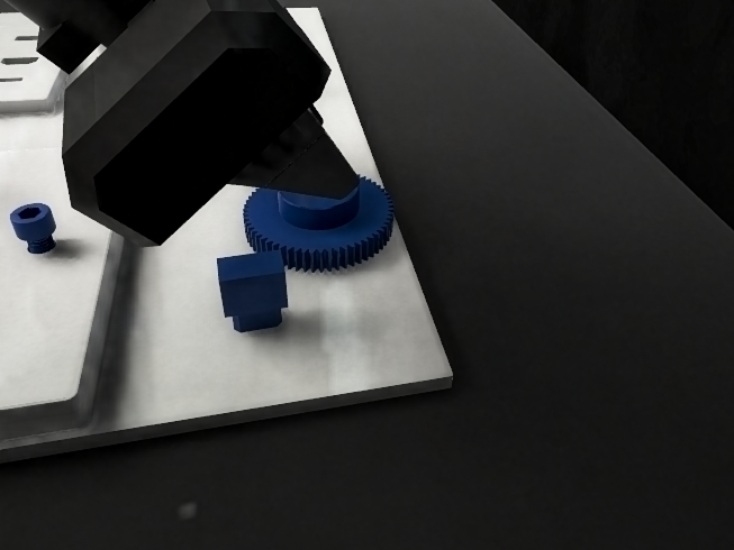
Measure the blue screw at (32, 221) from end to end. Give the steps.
Physical size ≈ 1.8 cm
Endpoints: (27, 204), (43, 253)
Size in the image = sqrt((43 - 27)^2 + (253 - 204)^2) = 52 px
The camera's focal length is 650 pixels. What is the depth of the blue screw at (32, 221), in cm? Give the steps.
Distance from the camera = focal length * physical size / size in the image = 650 * 1.8 / 52 = 22.5 cm
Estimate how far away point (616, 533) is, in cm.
18.1
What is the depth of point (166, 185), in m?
0.14
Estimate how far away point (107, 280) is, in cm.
22.9
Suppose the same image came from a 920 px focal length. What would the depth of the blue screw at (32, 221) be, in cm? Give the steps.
Distance from the camera = focal length * physical size / size in the image = 920 * 1.8 / 52 = 31.8 cm
